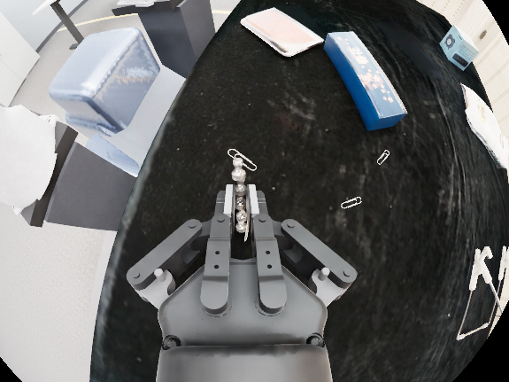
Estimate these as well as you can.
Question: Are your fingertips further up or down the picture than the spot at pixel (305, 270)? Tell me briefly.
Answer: The fingertips are further up in the picture.

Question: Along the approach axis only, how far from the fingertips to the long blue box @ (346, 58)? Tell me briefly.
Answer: Around 14.1 cm to go.

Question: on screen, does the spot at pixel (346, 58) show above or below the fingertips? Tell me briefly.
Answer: The spot at pixel (346, 58) appears above the fingertips in the shot.

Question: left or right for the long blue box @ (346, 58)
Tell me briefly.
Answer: Right, no doubt.

